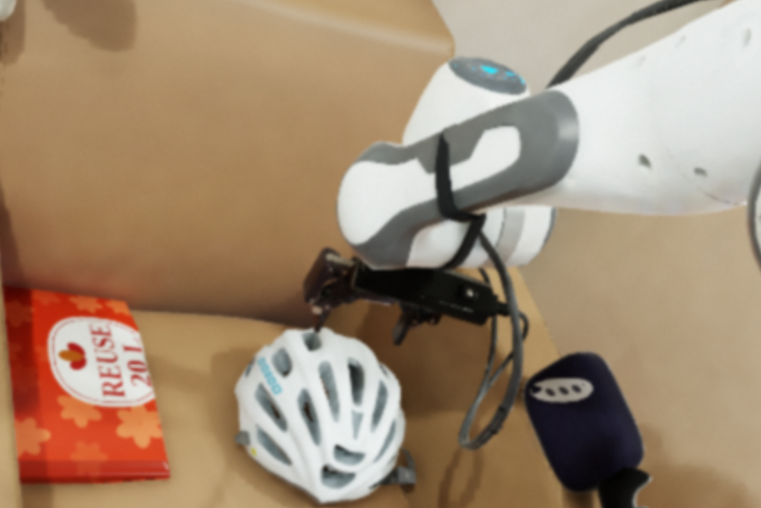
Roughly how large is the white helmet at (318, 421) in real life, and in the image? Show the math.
True span ~ 21.6 cm
Edge pixels: (301, 331), (334, 502)
Span in the image = sqrt((334 - 301)**2 + (502 - 331)**2) = 174 px
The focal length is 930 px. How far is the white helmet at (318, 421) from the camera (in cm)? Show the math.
Depth = focal length * true span / span in the image = 930 * 21.6 / 174 = 115.4 cm
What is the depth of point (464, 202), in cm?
62.6
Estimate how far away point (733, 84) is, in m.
0.474
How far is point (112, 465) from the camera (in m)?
1.015
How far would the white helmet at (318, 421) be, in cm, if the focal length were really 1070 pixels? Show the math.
Depth = focal length * true span / span in the image = 1070 * 21.6 / 174 = 132.8 cm
